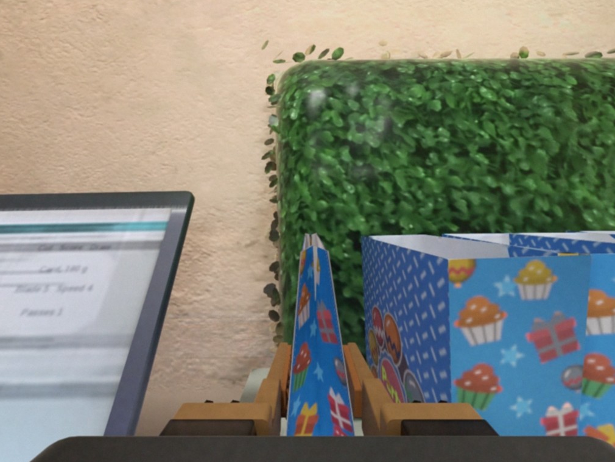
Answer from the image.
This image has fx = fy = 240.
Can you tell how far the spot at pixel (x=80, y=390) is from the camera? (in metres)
about 0.098 metres
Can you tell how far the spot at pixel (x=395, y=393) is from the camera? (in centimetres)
about 14.8 centimetres
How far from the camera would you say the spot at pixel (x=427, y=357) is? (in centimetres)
about 10.6 centimetres
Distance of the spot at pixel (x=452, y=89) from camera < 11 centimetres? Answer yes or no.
no
